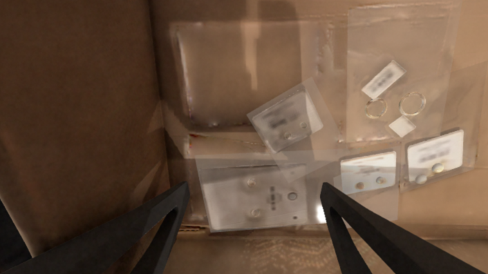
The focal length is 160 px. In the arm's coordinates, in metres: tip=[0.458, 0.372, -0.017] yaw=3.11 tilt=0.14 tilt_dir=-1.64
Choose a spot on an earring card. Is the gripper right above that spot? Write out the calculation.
Earring card: at (238, 196)
Going straight down, the gripper lands at: (256, 181)
Error right in the image ~ -0.014 m
Error up in the image ~ -0.012 m
Image right, in the arm's axes = (cos(yaw), sin(yaw)) = (cos(3.11), sin(3.11)) = (-1.000, 0.032)
Image up, in the arm's axes = (-sin(yaw), cos(yaw)) = (-0.032, -1.000)
Move = error right * image right + error up * image up = -0.014 * (-1.000, 0.032) + (-0.012) * (-0.032, -1.000) = (0.014, 0.012) m
New position = tip + move = (0.458, 0.372) + (0.014, 0.012) = (0.472, 0.384) m
Length of the move = sqrt(0.014**2 + 0.012**2) = 0.018 m
Lined up (within 0.02 m)? 0.018 < 0.02, so yes
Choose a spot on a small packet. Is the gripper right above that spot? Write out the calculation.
Small packet: at (288, 133)
Going straight down, the gripper lands at: (256, 181)
Error right in the image ~ 0.021 m
Error up in the image ~ 0.039 m
Image right, in the arm's axes = (cos(yaw), sin(yaw)) = (cos(3.11), sin(3.11)) = (-1.000, 0.032)
Image up, in the arm's axes = (-sin(yaw), cos(yaw)) = (-0.032, -1.000)
Move = error right * image right + error up * image up = 0.021 * (-1.000, 0.032) + 0.039 * (-0.032, -1.000) = (-0.022, -0.038) m
New position = tip + move = (0.458, 0.372) + (-0.022, -0.038) = (0.436, 0.334) m
Length of the move = sqrt((-0.022)**2 + (-0.038)**2) = 0.044 m
Lined up (within 0.02 m)? 0.044 >= 0.02, so no
